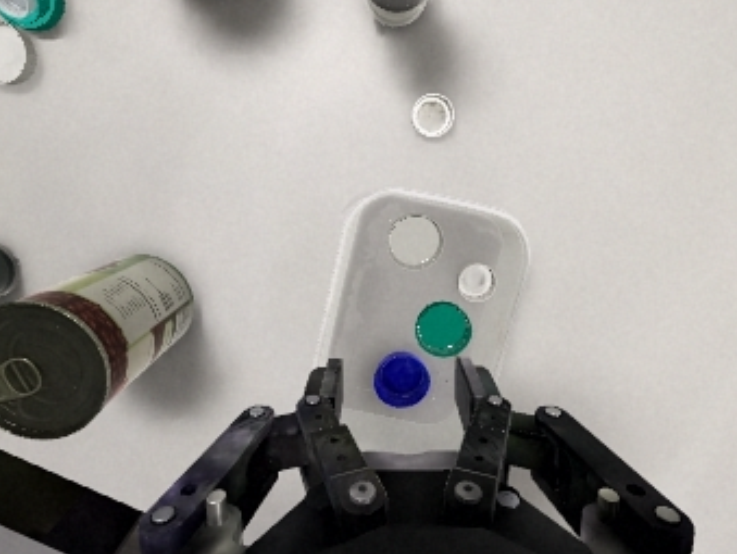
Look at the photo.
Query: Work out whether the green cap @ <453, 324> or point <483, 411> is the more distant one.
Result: The green cap @ <453, 324>
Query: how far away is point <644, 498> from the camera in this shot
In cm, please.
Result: 12.1 cm
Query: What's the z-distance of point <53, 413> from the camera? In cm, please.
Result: 24.9 cm
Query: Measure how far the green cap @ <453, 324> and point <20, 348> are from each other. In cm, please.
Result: 26.0 cm
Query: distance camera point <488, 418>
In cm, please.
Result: 15.7 cm
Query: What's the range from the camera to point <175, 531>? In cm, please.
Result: 11.5 cm
